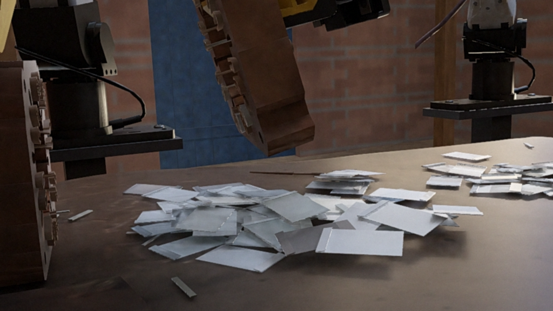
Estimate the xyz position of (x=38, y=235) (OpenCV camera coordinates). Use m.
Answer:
(-0.114, 0.038, 0.259)

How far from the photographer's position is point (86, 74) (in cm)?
55.9

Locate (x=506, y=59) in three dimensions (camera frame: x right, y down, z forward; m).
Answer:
(0.354, -0.148, 0.832)

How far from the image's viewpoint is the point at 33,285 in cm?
26.7

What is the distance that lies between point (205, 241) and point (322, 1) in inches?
6.03

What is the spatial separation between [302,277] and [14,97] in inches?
6.28

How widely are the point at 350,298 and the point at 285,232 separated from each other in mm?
67

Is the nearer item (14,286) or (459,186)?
(14,286)

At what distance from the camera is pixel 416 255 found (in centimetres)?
28.8

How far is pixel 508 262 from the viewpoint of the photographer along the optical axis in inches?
10.79

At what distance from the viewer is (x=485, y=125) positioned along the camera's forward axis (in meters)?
0.851

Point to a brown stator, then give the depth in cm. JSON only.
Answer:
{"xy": [242, 46], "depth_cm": 25.4}

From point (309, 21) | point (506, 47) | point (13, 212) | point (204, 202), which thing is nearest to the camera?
point (13, 212)

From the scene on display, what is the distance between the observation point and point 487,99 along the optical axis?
0.832 meters

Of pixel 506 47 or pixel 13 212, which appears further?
pixel 506 47

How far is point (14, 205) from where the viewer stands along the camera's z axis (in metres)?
0.254

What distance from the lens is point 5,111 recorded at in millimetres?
249

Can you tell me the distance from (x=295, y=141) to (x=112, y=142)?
0.366m
